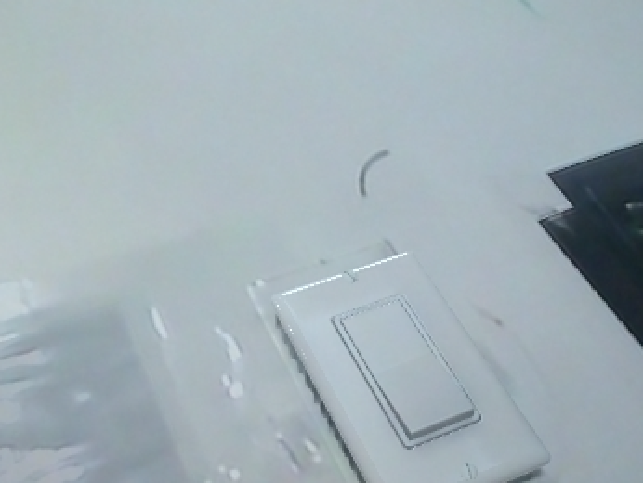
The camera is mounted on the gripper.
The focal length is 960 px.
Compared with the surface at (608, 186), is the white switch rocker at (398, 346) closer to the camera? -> yep
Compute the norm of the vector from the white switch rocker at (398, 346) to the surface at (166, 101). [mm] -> approximately 212 mm
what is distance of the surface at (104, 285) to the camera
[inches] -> approximately 16.8 in
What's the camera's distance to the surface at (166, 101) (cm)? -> approximately 51.2 cm
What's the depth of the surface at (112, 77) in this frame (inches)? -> approximately 20.6 in
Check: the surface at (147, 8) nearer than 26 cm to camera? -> nope
